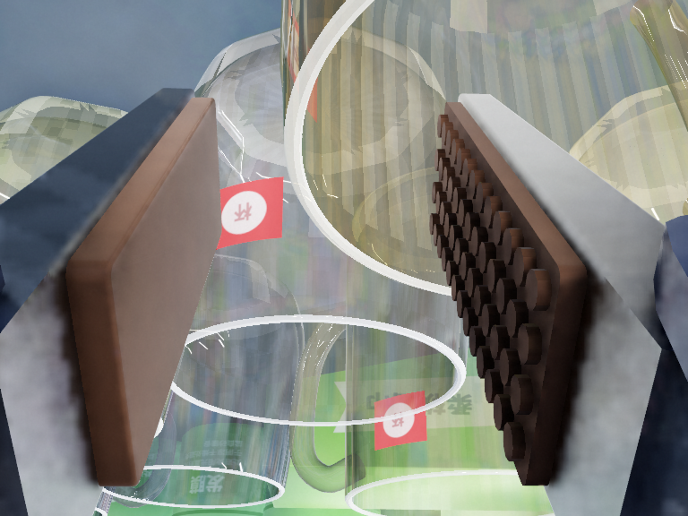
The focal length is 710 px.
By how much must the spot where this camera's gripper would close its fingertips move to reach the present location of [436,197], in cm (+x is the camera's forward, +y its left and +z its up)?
(-0.3, -1.5, -0.4)

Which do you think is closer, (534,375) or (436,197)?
(534,375)

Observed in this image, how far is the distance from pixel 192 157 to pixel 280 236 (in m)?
0.070

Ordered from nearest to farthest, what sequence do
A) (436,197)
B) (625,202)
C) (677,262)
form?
(677,262)
(625,202)
(436,197)

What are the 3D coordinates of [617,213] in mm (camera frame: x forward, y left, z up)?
(58, -22, 4)

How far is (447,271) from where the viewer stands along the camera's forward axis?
0.089 meters

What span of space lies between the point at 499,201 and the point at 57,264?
39 millimetres

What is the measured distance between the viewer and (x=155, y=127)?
0.078 m

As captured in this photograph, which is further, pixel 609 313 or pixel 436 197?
pixel 436 197

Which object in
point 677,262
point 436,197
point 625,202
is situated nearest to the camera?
point 677,262

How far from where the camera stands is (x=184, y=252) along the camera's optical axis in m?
0.076

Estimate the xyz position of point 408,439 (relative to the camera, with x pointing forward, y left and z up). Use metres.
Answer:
(0.202, -0.018, -0.051)

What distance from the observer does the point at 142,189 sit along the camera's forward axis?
0.206 ft

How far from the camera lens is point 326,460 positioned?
1.392 feet

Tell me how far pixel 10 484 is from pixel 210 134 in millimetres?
59

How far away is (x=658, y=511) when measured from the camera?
0.142ft

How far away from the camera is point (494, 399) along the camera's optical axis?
0.064 m

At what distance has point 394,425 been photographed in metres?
0.207

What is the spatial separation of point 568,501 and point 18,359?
0.131 feet

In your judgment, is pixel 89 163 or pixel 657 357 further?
pixel 89 163

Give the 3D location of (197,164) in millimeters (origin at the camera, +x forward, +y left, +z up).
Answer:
(83, 17, 11)

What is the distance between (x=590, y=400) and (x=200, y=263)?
0.051 metres

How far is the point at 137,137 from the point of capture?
0.075 metres

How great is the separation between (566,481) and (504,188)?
0.086 feet

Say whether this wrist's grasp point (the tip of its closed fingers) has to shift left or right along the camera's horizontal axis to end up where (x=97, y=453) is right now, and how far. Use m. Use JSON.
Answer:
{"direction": "left", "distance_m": 0.017}

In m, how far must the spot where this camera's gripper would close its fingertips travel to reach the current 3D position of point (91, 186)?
0.045

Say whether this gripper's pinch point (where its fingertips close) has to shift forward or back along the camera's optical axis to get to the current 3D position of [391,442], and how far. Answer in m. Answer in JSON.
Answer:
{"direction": "forward", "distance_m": 0.104}
